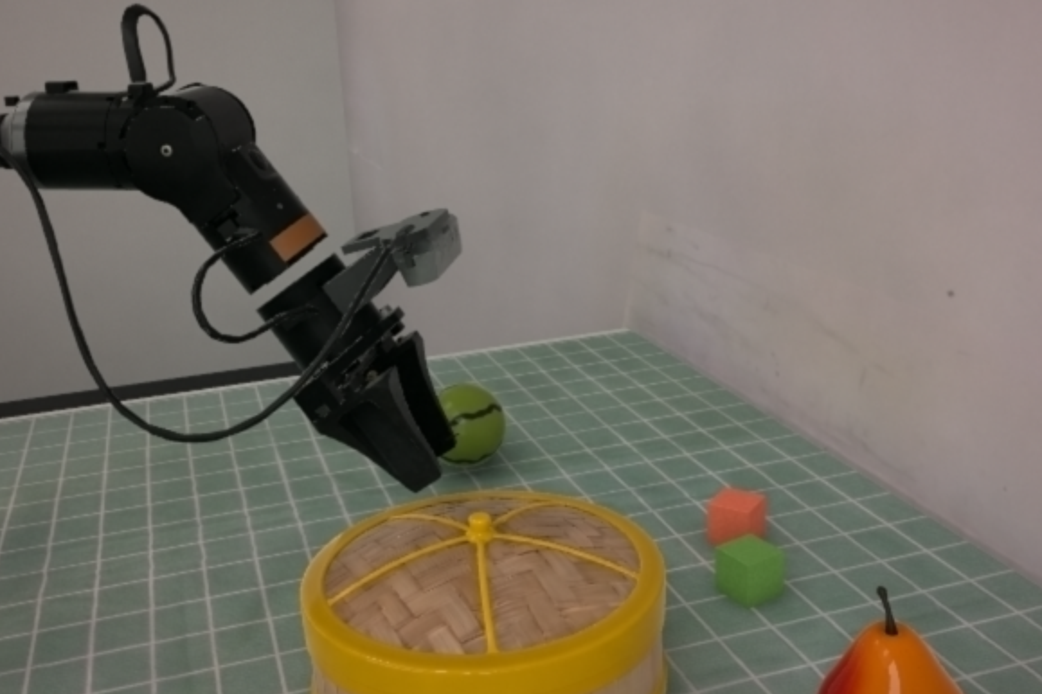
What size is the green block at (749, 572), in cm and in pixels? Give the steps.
True size ≈ 5.4 cm
Edge pixels: (749, 534), (749, 609)
Apparent size = 609 − 534 = 75 px
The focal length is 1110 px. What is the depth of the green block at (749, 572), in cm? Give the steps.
Distance = focal length × true size / apparent size = 1110 × 5.4 / 75 = 79.9 cm
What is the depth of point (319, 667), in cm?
62.5
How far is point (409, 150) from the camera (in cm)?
260.0
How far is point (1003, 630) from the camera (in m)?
0.718
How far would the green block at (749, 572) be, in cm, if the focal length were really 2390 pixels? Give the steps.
Distance = focal length × true size / apparent size = 2390 × 5.4 / 75 = 172.1 cm
